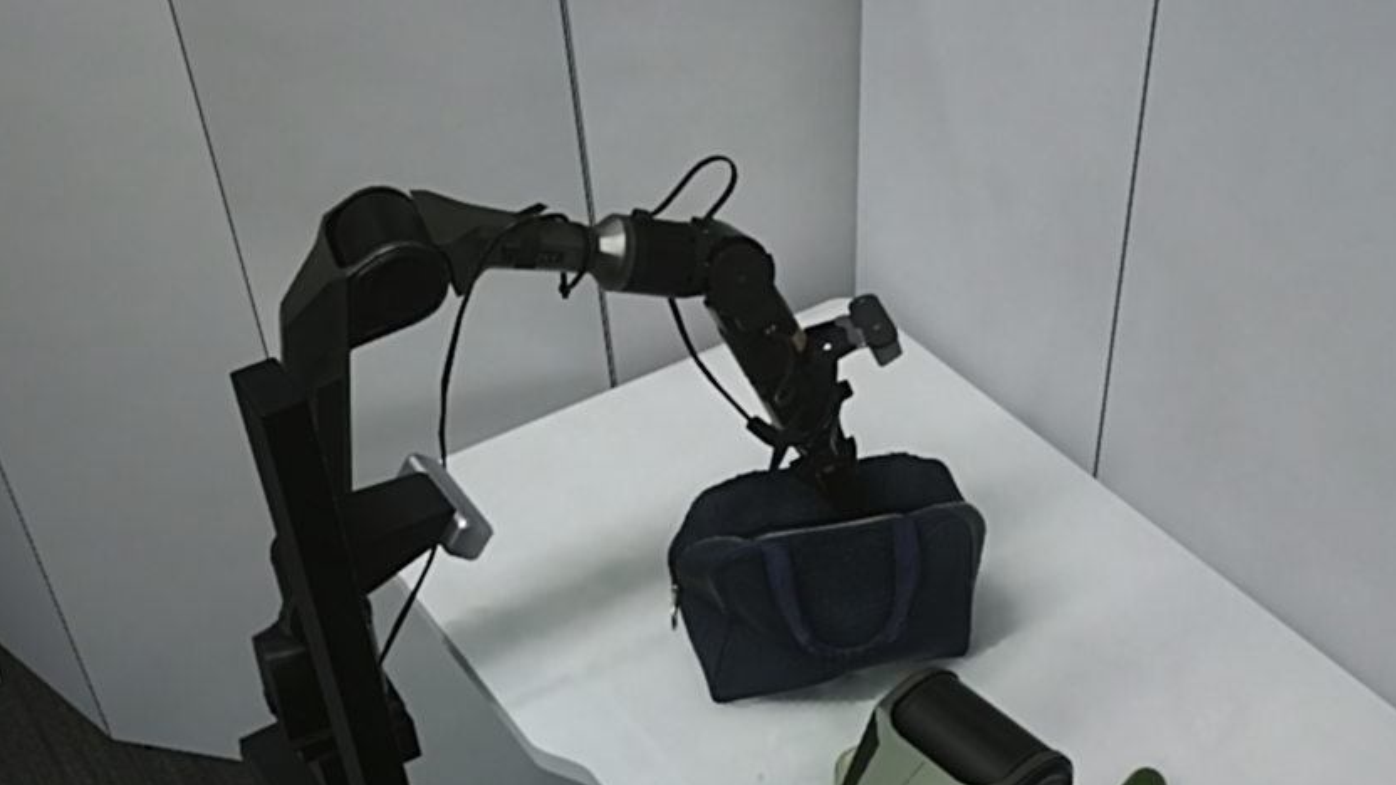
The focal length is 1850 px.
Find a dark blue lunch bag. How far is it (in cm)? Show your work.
Position in the image: (786, 591)
Endpoints: (671, 599), (984, 540)
Span in pixels = √((984 - 671)² + (599 - 540)²) = 319 px
Actual span ≈ 26.3 cm
Distance from the camera = focal length × actual span / span in pixels = 1850 × 26.3 / 319 = 152.5 cm
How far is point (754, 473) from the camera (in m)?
1.477
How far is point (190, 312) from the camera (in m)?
1.999
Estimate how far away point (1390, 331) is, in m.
1.367
